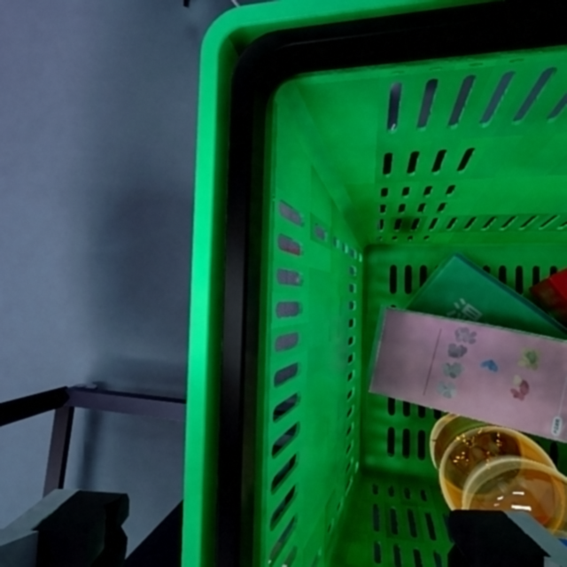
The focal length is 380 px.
Looking at this photo, what's the depth of the long pink box at (463, 351), in centimeters? Just the number.
20.4

Length of the straight line joining the spot at pixel (179, 52) and the green basket at (318, 146), in centimeters? Just the number.
122.8

Which is the closer of the two, the spot at pixel (179, 52) or the green basket at (318, 146)?
green basket at (318, 146)

